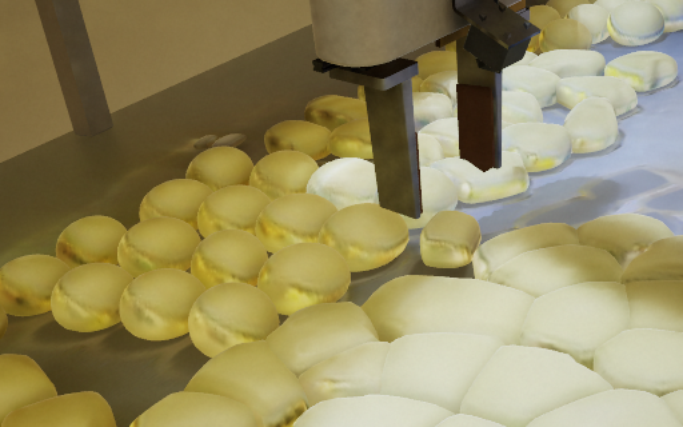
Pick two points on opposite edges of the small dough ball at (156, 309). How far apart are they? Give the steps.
Real size ≈ 4.2 cm
Edge pixels: (144, 338), (174, 268)
Apparent size = √((174 - 144)² + (338 - 268)²) = 76 px
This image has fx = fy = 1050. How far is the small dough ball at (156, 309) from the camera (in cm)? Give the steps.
Distance from the camera = focal length × real size / apparent size = 1050 × 4.2 / 76 = 58.0 cm
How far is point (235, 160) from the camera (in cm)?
74.5
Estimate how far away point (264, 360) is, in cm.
47.4
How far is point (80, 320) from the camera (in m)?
0.583
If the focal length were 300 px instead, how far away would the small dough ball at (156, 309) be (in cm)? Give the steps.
Distance from the camera = focal length × real size / apparent size = 300 × 4.2 / 76 = 16.6 cm
